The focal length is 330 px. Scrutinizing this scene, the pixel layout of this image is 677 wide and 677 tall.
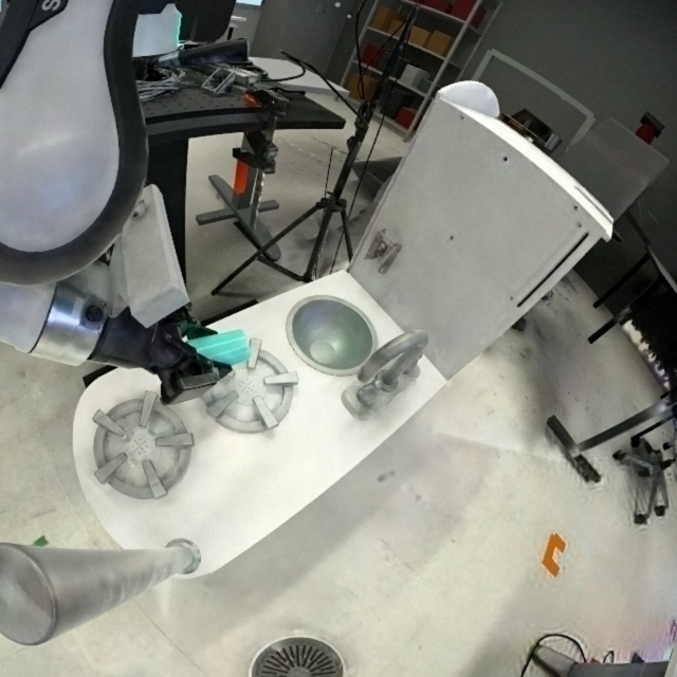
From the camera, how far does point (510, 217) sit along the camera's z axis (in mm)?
386

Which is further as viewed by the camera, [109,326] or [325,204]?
[325,204]

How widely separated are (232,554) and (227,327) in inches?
13.02

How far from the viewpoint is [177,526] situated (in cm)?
32.1

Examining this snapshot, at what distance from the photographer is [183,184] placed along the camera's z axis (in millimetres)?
497

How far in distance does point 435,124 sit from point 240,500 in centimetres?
57.4

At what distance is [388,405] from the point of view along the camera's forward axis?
519mm

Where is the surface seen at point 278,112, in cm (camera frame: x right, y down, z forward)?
(-8.5, -32.2, 39.4)

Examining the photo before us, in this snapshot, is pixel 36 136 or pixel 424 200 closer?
pixel 36 136

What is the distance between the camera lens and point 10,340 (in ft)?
0.48

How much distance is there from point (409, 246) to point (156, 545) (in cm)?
56.8

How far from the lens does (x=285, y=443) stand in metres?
0.43

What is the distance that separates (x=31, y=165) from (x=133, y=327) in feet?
0.60

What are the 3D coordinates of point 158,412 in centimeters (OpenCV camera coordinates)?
(-23.5, 9.6, 38.3)

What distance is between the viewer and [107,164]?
3.63 inches

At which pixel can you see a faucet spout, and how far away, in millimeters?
(396, 347), 378 millimeters

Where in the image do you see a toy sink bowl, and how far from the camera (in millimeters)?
[332, 322], 629 millimeters

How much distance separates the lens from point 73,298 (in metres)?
0.17

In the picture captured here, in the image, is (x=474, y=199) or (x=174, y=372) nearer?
(x=174, y=372)
